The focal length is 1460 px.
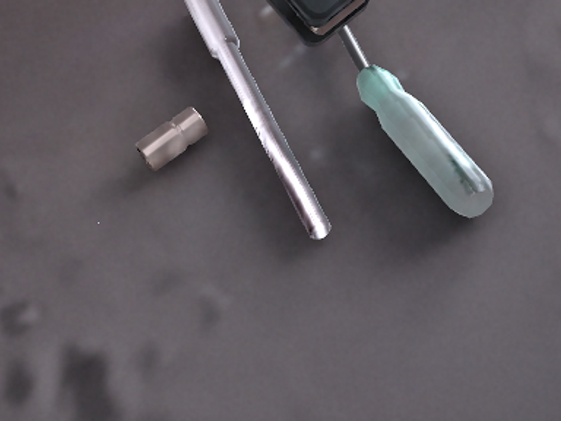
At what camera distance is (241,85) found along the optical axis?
535mm

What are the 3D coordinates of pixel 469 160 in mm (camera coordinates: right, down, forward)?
(62, -17, 481)

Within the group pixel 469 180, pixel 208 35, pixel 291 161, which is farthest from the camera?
pixel 208 35

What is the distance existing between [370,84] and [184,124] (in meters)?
0.07

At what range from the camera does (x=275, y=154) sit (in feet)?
1.68

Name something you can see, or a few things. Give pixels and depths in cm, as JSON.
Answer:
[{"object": "socket", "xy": [154, 148], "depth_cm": 52.7}, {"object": "steel rod", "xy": [206, 18], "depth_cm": 55.7}, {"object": "green screwdriver", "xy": [421, 151], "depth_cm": 48.7}]

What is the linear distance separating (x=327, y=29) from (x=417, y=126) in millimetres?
127

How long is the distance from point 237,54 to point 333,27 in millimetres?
170

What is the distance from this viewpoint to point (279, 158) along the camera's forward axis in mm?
510

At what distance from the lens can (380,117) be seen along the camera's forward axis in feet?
1.66

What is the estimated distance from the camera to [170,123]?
1.742ft

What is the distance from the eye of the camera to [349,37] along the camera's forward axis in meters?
0.53

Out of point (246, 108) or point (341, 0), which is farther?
point (246, 108)

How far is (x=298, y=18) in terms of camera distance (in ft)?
1.24

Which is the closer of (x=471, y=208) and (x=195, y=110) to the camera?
(x=471, y=208)

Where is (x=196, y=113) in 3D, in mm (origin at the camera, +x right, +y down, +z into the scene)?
(-30, -35, 530)

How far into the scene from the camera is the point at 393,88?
1.667 feet
